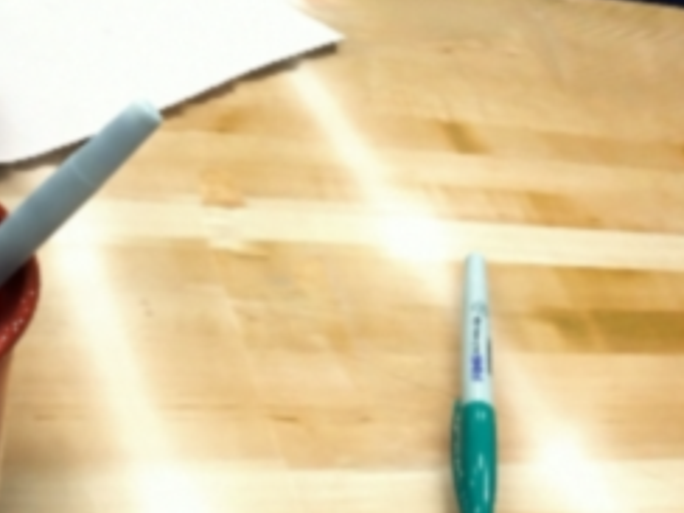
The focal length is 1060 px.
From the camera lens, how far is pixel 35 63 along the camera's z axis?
461 mm

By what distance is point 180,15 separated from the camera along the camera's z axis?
529 mm

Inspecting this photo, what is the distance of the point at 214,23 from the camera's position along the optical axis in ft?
1.74

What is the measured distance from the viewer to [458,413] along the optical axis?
0.35m

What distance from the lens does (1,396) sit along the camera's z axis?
0.826 feet

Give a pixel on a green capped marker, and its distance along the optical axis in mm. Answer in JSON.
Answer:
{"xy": [477, 301], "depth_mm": 400}

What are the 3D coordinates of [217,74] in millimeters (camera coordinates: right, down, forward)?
(-57, -83, 488)

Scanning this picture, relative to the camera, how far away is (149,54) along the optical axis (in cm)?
49.0

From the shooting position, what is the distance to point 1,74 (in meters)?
0.45

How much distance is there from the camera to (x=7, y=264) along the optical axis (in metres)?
0.24
